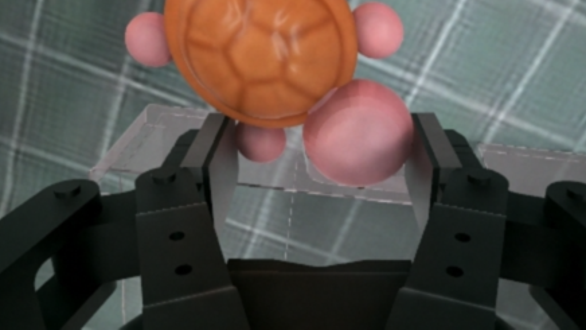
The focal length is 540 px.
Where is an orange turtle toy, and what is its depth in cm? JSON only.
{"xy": [253, 22], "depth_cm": 12.5}
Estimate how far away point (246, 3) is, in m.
0.12
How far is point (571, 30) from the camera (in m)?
0.22
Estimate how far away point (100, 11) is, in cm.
21.7
